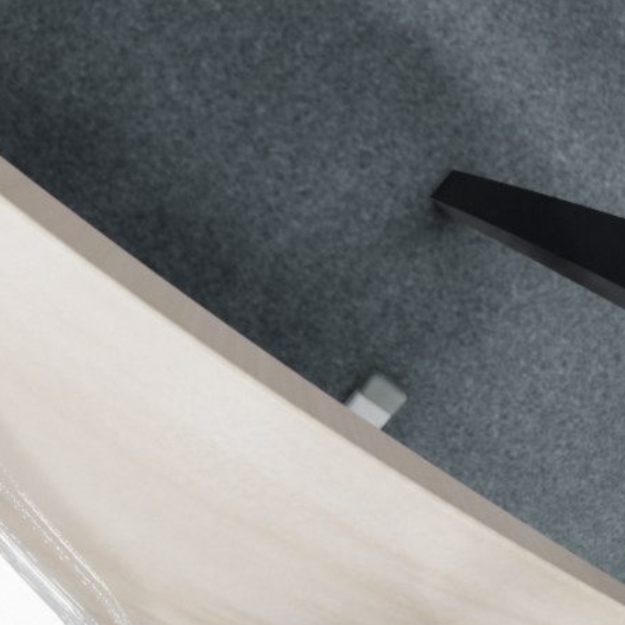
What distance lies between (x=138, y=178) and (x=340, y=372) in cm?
33.3

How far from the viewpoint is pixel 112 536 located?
0.321ft

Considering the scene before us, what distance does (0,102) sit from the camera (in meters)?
0.61

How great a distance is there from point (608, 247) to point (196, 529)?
31.9 cm

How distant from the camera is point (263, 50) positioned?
0.63 m

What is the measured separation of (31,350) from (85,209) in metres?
0.62

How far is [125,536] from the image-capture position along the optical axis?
0.10m

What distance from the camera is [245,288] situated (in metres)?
0.70

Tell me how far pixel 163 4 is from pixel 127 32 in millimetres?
49

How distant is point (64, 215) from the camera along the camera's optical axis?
92mm

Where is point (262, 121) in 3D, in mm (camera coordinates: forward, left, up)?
(650, 58, 209)

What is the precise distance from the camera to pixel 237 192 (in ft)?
2.20

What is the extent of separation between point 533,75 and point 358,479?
684 millimetres

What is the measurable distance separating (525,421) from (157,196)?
1.834ft

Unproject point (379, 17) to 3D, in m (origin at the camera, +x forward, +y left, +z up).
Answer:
(0.623, -0.066, 0.329)

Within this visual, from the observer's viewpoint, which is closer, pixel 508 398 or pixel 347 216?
pixel 347 216

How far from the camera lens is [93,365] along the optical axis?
89 mm

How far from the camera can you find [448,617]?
11.1 cm

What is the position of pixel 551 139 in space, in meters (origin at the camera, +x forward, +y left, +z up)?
(0.679, -0.285, 0.213)
